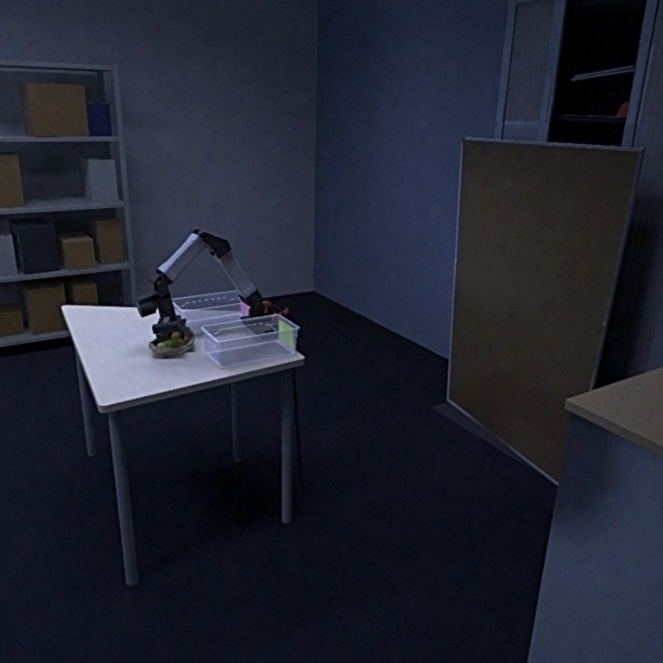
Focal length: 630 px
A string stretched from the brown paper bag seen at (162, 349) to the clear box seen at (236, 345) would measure 0.9 ft.
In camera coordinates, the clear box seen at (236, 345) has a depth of 7.2 ft.
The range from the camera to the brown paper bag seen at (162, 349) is 7.4 ft.
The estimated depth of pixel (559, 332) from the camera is 8.5 ft.
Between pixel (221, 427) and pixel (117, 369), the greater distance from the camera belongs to pixel (221, 427).
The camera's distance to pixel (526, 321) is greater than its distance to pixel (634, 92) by 1.3 ft.
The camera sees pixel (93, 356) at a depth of 7.4 ft.
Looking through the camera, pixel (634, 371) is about 8.4 ft away.
